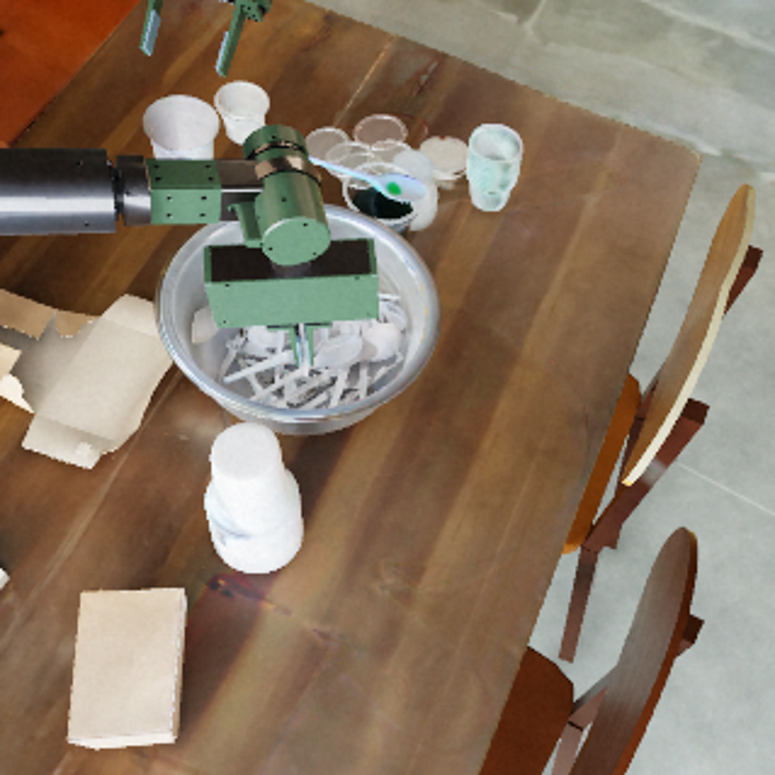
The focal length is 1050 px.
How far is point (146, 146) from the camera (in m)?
1.37
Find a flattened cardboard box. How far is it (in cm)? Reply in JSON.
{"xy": [83, 389], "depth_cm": 119.4}
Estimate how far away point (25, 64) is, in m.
1.64
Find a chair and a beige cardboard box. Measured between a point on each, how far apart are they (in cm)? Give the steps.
Chair: at (598, 768), depth ≈ 99.4 cm
Beige cardboard box: at (134, 703), depth ≈ 99.5 cm
Gap in the image plane ≈ 44.5 cm
Depth gap = 99.5 - 99.4 = 0.1 cm
Straight-line distance = √(gap in the image plane² + depth gap²) = √(44.5² + 0.1²) = 44.5 cm
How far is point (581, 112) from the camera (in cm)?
153.4
